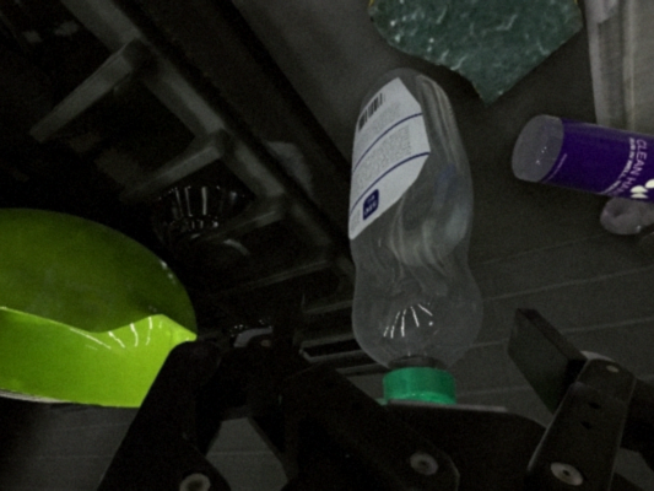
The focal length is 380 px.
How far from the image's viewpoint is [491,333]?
395mm

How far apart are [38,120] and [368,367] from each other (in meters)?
0.353

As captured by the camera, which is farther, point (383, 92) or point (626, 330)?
point (626, 330)

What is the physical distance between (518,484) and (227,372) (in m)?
0.074

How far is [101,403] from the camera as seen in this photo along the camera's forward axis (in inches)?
12.00

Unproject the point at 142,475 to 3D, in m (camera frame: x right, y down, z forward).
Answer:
(-0.033, 0.042, 0.069)

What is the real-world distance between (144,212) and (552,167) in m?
0.348

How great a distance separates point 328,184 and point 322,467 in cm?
23.5

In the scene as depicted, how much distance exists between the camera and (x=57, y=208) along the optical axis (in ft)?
1.213

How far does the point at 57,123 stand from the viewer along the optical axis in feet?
0.655

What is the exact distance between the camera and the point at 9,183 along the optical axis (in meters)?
0.347

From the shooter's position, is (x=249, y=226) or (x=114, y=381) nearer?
(x=249, y=226)

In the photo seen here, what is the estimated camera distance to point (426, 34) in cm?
22.7

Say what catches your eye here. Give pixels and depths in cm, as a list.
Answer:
- stove grate (178, 87): 19.6 cm
- clear dish soap bottle (416, 220): 18.3 cm
- purple bottle (619, 152): 26.6 cm

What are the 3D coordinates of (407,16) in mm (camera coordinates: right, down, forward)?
(46, -130, 219)

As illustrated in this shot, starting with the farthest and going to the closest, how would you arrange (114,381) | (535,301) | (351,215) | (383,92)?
(535,301) > (114,381) > (383,92) > (351,215)

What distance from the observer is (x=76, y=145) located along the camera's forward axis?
306 millimetres

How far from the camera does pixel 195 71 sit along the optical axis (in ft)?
0.648
